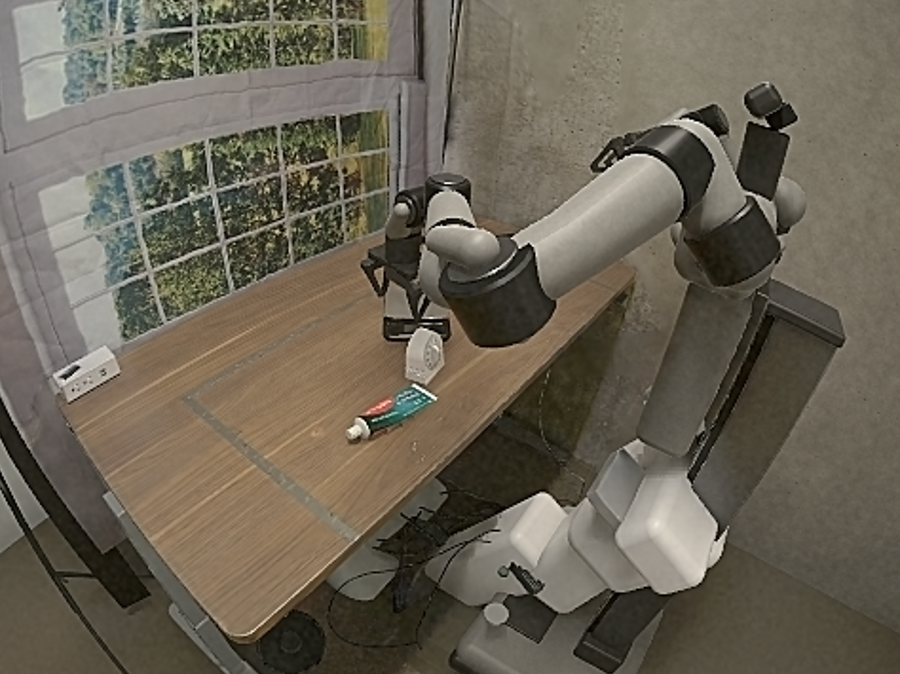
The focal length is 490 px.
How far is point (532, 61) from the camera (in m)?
1.306
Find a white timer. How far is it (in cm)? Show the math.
Position in the image: (424, 352)
Endpoints: (425, 328), (425, 384)
Size in pixels = 384 − 328 = 56 px
True size ≈ 10.5 cm
Depth = focal length × true size / size in pixels = 490 × 10.5 / 56 = 91.9 cm
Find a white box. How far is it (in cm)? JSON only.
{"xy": [92, 367], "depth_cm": 83.1}
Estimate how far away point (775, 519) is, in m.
1.520
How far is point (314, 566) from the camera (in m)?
0.614
